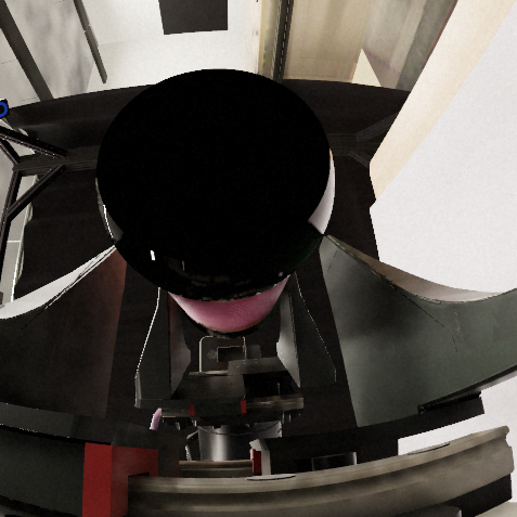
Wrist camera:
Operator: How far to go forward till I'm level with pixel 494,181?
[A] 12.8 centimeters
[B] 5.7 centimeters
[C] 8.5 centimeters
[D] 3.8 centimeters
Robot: [A]
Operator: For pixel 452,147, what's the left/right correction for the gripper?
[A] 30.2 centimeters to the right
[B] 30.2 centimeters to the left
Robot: [A]
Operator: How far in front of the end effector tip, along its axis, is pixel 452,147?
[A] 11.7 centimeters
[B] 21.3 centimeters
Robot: [B]
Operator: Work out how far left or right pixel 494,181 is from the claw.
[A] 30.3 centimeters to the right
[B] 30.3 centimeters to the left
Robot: [A]
